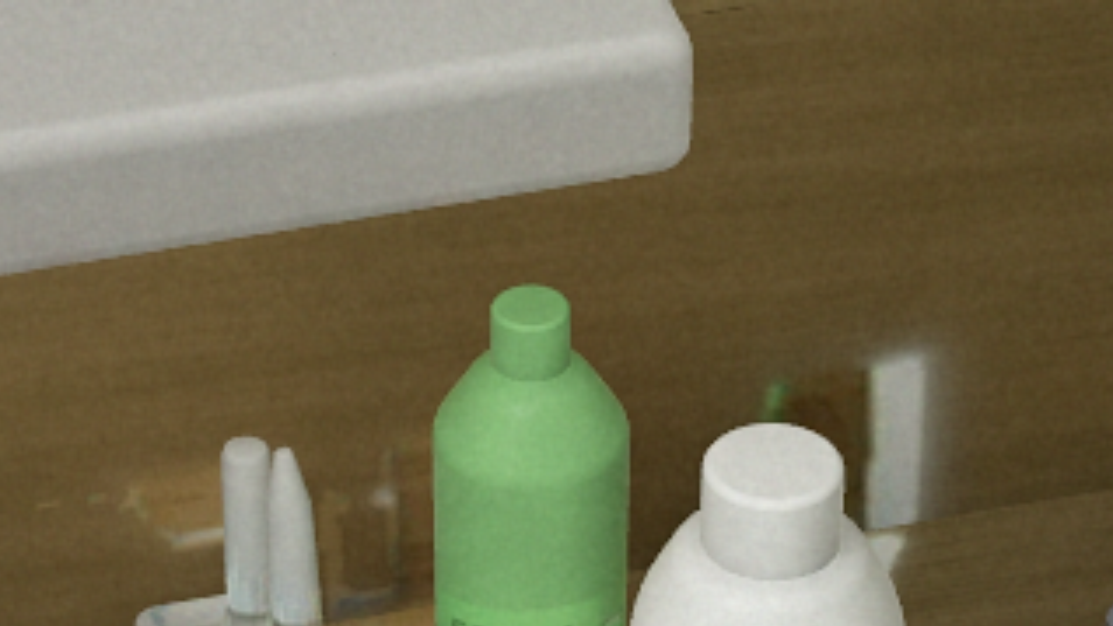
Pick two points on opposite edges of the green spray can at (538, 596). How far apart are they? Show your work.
Real size ~ 5.9 cm
Endpoints: (434, 596), (625, 596)
Size in pixels = 625 - 434 = 191 px
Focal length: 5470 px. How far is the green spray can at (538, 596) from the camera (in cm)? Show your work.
Depth = focal length * real size / size in pixels = 5470 * 5.9 / 191 = 169.0 cm
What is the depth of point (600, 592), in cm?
168.4
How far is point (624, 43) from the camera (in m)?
0.975
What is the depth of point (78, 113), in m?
0.957
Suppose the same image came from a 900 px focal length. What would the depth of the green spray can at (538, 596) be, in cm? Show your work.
Depth = focal length * real size / size in pixels = 900 * 5.9 / 191 = 27.8 cm
